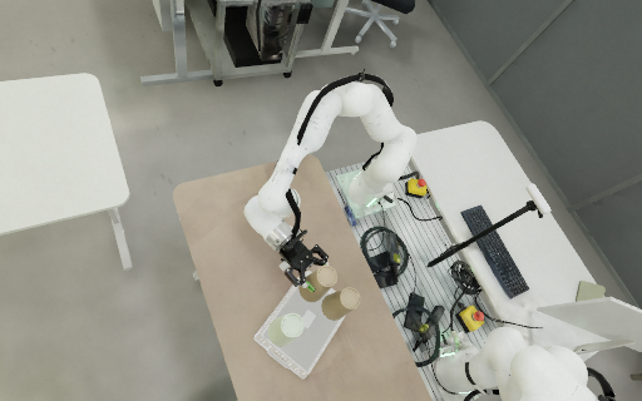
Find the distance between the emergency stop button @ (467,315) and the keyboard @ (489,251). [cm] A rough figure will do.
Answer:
Roughly 33 centimetres.
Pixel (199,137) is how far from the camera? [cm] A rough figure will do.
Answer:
Roughly 246 centimetres.
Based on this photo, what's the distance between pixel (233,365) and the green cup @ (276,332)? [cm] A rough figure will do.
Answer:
Roughly 22 centimetres.
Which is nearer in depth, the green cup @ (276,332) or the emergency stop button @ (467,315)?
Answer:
The green cup.
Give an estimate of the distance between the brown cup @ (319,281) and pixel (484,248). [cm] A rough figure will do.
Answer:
Roughly 98 centimetres.
